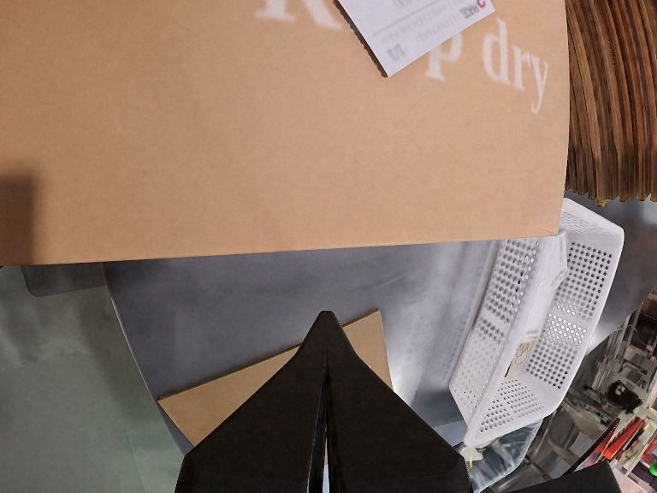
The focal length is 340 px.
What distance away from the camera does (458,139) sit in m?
0.130

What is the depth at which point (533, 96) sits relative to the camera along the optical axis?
0.467ft

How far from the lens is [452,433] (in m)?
0.603

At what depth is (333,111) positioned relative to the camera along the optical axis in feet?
0.350

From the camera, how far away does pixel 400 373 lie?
48.7 centimetres

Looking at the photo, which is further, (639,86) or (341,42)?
(639,86)

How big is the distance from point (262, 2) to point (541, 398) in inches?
30.69

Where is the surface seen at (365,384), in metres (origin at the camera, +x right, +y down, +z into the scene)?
(0.008, 0.028, 0.064)

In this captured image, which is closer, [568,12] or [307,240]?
[307,240]

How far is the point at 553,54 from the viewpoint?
142 millimetres

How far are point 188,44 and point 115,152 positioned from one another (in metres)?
0.039

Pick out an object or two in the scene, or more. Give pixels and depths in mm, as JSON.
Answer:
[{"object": "white plastic basket", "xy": [577, 224], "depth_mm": 456}]

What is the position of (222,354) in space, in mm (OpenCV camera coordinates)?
(-126, 129, 376)

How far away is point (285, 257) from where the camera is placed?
372mm

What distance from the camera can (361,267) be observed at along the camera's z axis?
41.0 cm

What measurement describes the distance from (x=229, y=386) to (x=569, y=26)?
0.514 m

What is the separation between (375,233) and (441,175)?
38 mm

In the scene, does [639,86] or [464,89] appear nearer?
[464,89]
